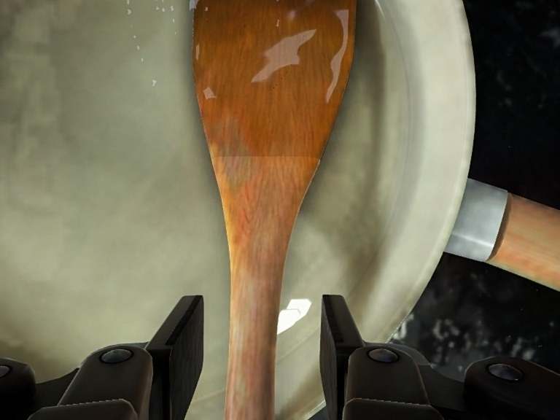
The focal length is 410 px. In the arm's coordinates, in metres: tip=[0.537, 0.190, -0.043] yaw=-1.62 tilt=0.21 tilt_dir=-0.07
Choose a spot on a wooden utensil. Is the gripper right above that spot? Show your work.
Wooden utensil: pixel (292, 116)
Going straight down, the gripper lands at: (264, 316)
Error right in the picture ≈ 0.011 m
Error up in the picture ≈ 0.082 m
Picture right, in the arm's axes = (cos(yaw), sin(yaw)) = (cos(-1.62), sin(-1.62)) = (-0.049, -0.999)
Picture up, in the arm's axes = (-sin(yaw), cos(yaw)) = (0.999, -0.049)
Move = error right × picture right + error up × picture up = 0.011 × (-0.049, -0.999) + 0.082 × (0.999, -0.049) = (0.081, -0.015) m
Goal = tip + move = (0.537, 0.190) + (0.081, -0.015) = (0.618, 0.175) m
Length of the move = √(0.081² + (-0.015)²) = 0.082 m
Lined up (within 0.02 m)? 0.082 ≥ 0.02, so no
